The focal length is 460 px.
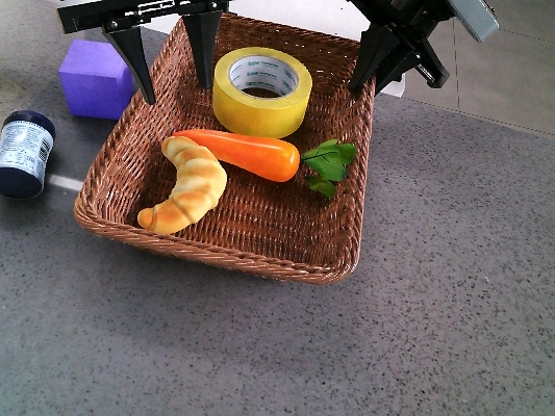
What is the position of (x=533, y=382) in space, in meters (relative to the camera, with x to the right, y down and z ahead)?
(0.222, 0.151, 0.404)

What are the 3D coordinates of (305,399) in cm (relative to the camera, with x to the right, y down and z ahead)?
(2.2, 15.3, 36.4)

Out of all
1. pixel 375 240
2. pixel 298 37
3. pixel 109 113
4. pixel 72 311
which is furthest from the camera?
pixel 298 37

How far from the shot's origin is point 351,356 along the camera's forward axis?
392 millimetres

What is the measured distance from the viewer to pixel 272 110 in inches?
18.78

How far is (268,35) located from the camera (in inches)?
21.92

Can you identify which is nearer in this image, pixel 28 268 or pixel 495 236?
pixel 28 268

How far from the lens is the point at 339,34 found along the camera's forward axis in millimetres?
836

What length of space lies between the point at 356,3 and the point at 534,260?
0.330 metres

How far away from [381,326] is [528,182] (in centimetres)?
28.6

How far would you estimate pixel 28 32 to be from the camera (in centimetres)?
58.7

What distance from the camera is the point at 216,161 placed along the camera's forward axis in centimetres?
44.2

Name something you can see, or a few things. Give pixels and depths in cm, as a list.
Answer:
- golden croissant [196,195]: 41.0 cm
- yellow tape roll [251,72]: 54.3 cm
- orange toy carrot [329,156]: 44.7 cm

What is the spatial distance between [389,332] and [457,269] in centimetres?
10.8

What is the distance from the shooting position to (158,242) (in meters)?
0.351

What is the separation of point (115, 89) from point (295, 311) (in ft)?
0.983

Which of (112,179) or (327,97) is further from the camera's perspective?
(327,97)

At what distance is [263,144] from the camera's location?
453 millimetres
